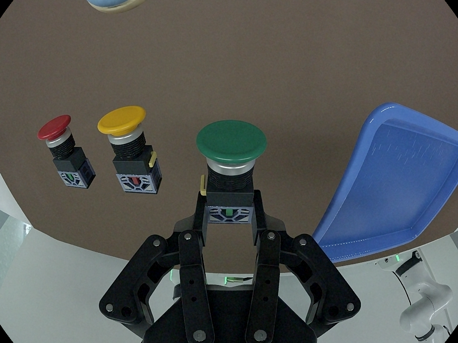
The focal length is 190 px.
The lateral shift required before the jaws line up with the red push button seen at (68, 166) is 6 inches left.
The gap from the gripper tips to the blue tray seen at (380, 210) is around 10 inches.
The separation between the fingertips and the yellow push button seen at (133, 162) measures 3 inches.
